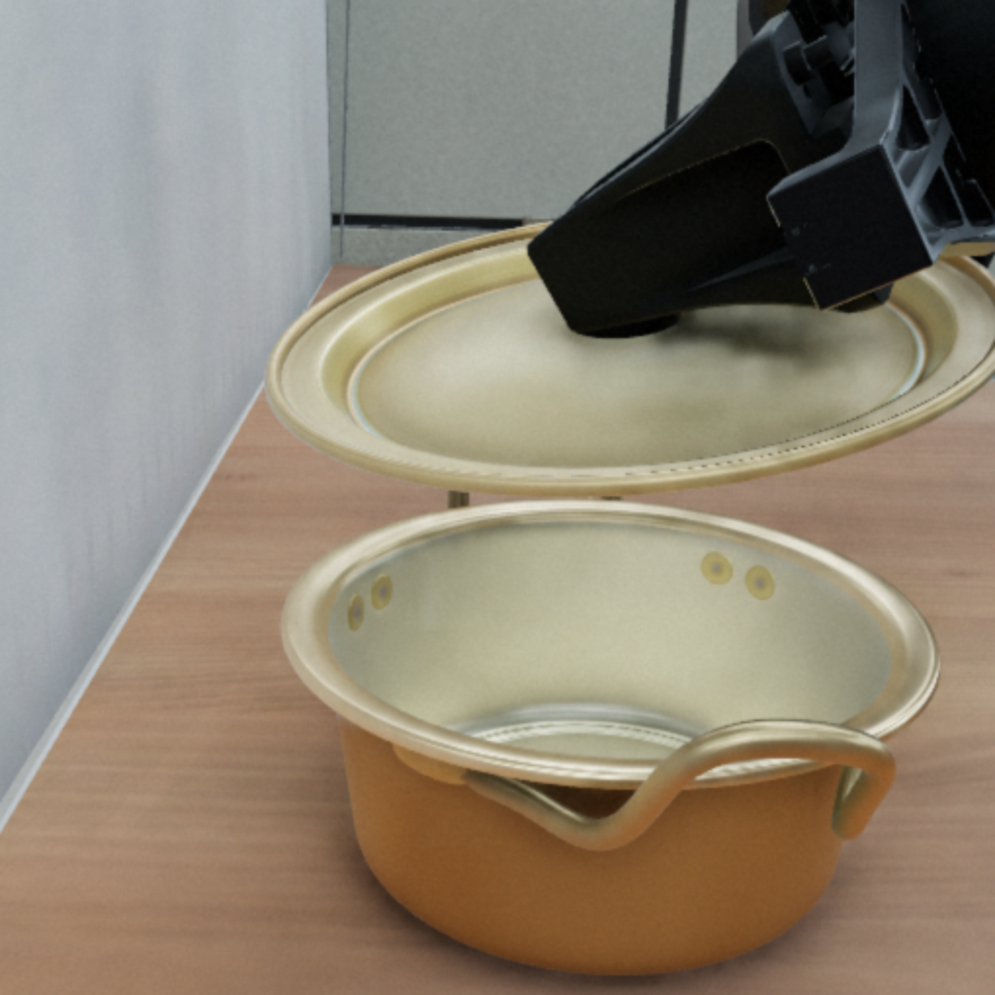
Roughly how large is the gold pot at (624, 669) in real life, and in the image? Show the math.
Actual size ≈ 12.8 cm
Edge pixels: (309, 688), (893, 783)
Apparent size = √((893 - 309)² + (783 - 688)²) = 592 px
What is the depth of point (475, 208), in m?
1.134
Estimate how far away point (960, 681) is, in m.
0.481
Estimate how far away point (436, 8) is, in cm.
107.5
